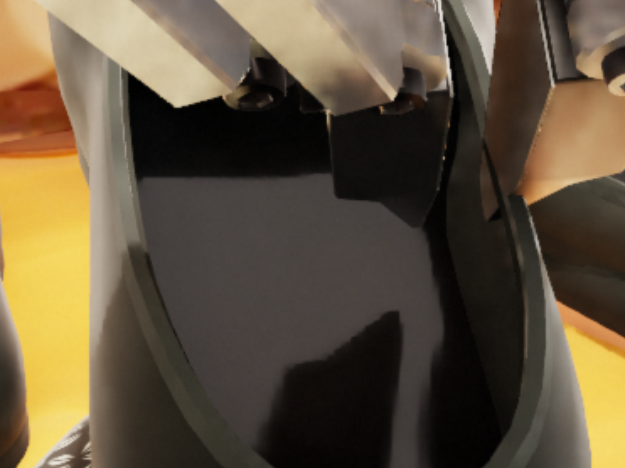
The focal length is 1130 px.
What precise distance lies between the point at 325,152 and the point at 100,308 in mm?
88

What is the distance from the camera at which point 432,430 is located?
0.164 metres

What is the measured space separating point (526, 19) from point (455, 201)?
8.1 centimetres

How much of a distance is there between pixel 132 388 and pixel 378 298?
2.92 inches

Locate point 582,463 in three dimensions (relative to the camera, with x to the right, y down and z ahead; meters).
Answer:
(0.028, 0.024, 0.119)

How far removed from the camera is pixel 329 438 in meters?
0.162

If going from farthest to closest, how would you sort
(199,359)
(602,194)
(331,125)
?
(602,194)
(199,359)
(331,125)

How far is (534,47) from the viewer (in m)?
0.117

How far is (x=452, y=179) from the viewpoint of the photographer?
0.679 ft

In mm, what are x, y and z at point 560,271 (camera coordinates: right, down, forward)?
(103, 16, 478)

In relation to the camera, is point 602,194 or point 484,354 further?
point 602,194

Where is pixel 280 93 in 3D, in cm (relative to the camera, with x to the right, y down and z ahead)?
(-0.3, -1.2, 9.8)

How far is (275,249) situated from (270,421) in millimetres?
39

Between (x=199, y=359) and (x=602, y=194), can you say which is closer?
(x=199, y=359)

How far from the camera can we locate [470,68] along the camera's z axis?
0.566ft

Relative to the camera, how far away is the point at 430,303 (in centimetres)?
18.6

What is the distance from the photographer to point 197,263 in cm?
19.2

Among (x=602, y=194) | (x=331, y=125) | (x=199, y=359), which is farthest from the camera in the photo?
(x=602, y=194)

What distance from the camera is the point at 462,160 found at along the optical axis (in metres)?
0.203

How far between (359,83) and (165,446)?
0.043 meters

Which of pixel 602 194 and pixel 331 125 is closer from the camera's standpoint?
pixel 331 125

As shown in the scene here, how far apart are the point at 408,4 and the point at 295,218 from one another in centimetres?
10.3

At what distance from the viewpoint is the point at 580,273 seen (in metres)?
0.470
